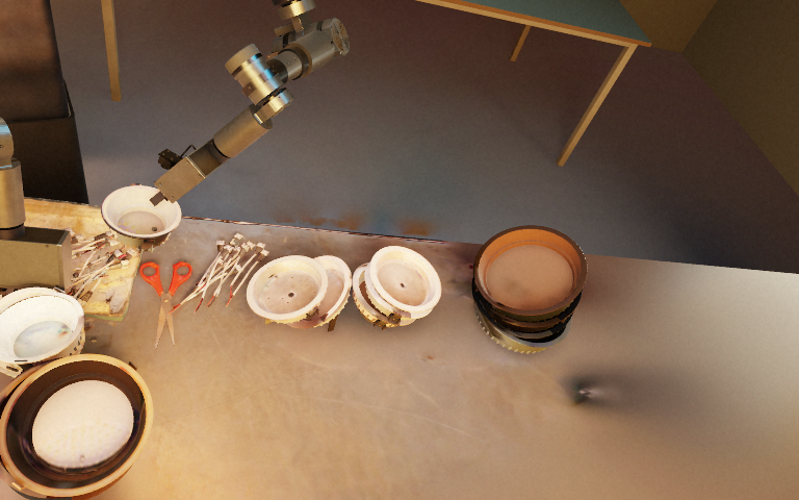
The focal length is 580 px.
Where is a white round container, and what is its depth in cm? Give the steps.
Pixel: (135, 216)
Endpoints: (108, 195), (169, 236)
Apparent size = sqrt((169 - 108)**2 + (236 - 195)**2) = 73 px
Actual size ~ 11.9 cm
Distance from the camera = focal length * actual size / apparent size = 580 * 11.9 / 73 = 94.5 cm
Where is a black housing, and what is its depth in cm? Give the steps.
Pixel: (61, 425)
Endpoints: (76, 354), (76, 495)
Apparent size = 495 - 354 = 141 px
Actual size ~ 17.4 cm
Distance from the camera = focal length * actual size / apparent size = 580 * 17.4 / 141 = 71.6 cm
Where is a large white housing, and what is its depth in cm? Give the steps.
Pixel: (405, 279)
Endpoints: (377, 252), (432, 307)
Apparent size = sqrt((432 - 377)**2 + (307 - 252)**2) = 78 px
Actual size ~ 14.5 cm
Distance from the camera = focal length * actual size / apparent size = 580 * 14.5 / 78 = 107.8 cm
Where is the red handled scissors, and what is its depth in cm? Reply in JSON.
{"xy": [164, 304], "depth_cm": 99.2}
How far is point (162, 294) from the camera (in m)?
1.004
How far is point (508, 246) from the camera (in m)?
1.159
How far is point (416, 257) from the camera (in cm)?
110.5
